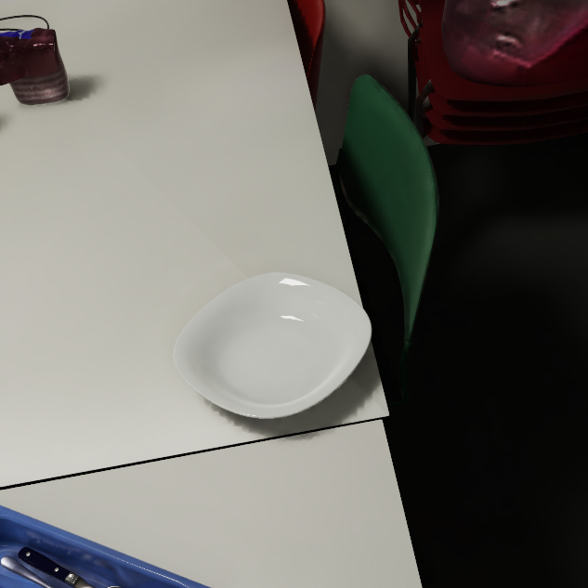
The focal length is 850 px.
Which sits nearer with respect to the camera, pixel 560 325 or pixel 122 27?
pixel 122 27

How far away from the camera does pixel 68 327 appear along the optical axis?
1.094m

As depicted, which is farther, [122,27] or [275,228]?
[122,27]

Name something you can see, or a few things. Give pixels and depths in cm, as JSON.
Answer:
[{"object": "teaspoon", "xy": [41, 564], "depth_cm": 83.2}, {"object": "dark maroon snack bag", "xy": [36, 58], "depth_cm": 143.2}, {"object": "silver cutlery", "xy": [10, 566], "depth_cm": 84.6}, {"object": "white bowl", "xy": [319, 340], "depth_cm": 100.3}]

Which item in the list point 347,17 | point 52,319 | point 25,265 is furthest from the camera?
point 347,17

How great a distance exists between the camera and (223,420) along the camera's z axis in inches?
37.24

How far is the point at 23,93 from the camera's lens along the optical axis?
1.516 m

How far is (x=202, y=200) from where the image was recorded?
4.104ft

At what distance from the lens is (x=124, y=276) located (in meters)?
1.151

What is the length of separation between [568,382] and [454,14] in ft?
2.625

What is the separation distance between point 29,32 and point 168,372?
74.5 cm

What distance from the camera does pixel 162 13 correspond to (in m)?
1.736

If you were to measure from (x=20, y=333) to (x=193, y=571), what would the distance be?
43.8cm

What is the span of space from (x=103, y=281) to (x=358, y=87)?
0.547 m

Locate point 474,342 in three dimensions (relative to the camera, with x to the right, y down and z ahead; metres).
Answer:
(0.411, 0.110, 1.943)

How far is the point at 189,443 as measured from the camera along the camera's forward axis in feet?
3.049

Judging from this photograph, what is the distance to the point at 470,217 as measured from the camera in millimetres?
2257

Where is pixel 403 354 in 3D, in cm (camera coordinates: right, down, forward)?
(15.0, 8.3, 116.7)
